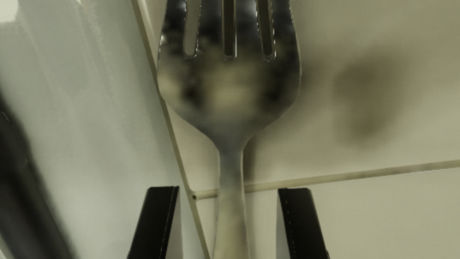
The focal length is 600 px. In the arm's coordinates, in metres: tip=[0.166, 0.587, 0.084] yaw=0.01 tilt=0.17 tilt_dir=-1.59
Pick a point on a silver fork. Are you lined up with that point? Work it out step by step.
Silver fork: at (219, 104)
Going straight down, the gripper lands at: (230, 167)
Offset right in the image: about -0.002 m
Offset up in the image: about 0.025 m
Image right, in the arm's axes = (cos(yaw), sin(yaw)) = (cos(0.01), sin(0.01)) = (1.000, 0.010)
Image up, in the arm's axes = (-sin(yaw), cos(yaw)) = (-0.010, 1.000)
Move = offset right * image right + offset up * image up = -0.002 * (1.000, 0.010) + 0.025 * (-0.010, 1.000) = (-0.002, 0.025) m
Target = tip + move = (0.166, 0.587) + (-0.002, 0.025) = (0.164, 0.612) m
Length of the move = sqrt((-0.002)^2 + 0.025^2) = 0.025 m
Lined up (within 0.02 m)? 0.025 >= 0.02, so no
